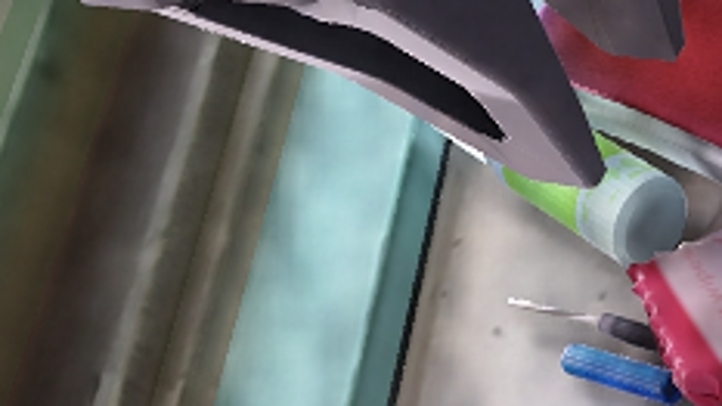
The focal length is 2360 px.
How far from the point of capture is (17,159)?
0.829m

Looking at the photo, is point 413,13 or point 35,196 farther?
point 35,196

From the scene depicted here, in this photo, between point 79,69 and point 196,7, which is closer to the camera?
point 196,7

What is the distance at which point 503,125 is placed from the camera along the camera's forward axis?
0.322 m

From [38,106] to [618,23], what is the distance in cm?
52.7

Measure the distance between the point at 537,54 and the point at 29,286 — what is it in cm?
53.5

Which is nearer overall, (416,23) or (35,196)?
(416,23)

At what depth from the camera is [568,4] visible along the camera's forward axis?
34.5 cm

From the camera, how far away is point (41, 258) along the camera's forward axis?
2.715 feet

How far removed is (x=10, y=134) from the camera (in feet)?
2.722

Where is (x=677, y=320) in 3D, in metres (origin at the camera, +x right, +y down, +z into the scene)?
(0.090, 0.033, 0.674)

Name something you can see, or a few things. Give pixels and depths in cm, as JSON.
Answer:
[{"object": "blue battery", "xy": [608, 364], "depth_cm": 69.2}]

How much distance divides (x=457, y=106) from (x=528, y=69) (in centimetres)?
2.8

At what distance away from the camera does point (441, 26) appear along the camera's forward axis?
0.282 meters

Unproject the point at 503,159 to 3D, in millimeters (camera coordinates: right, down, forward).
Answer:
(20, -6, 339)

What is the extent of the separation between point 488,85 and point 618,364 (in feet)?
1.298

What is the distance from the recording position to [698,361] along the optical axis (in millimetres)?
659

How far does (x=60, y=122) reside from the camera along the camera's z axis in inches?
33.62
